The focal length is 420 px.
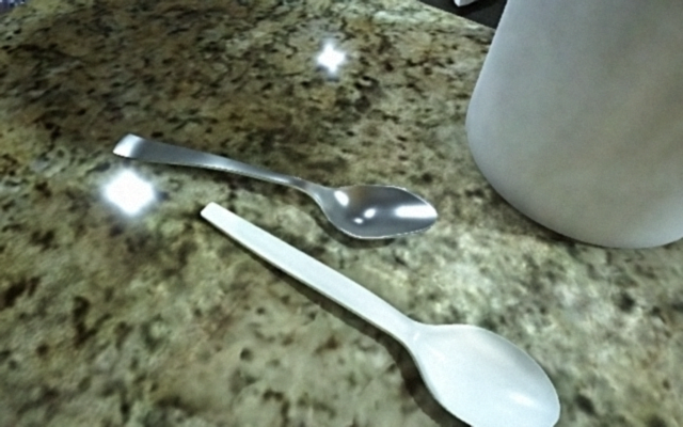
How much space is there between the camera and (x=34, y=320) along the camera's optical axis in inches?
6.77

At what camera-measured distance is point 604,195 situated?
0.587ft

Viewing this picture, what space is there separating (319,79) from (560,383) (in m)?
0.210

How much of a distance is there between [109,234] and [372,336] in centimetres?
13.1

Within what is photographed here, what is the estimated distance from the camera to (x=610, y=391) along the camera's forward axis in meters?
0.166

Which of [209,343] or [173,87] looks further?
[173,87]

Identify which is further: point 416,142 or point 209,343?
point 416,142

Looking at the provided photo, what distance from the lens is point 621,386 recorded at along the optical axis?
168 millimetres

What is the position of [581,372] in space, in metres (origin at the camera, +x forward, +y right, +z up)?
(0.170, 0.097, -0.064)

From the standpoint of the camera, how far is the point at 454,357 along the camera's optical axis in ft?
0.555

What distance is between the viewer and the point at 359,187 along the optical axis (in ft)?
0.694

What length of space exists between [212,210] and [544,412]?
16.1cm

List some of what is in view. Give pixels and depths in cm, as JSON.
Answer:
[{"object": "metal utensil", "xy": [353, 203], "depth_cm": 21.1}, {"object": "white spoon", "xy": [525, 395], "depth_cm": 15.6}]

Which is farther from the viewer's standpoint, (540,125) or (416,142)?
(416,142)

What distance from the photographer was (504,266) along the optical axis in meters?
0.197

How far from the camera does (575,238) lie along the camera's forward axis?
205mm

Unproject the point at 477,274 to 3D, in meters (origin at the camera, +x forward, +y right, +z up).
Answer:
(0.193, 0.063, -0.028)

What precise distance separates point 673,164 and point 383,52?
187mm
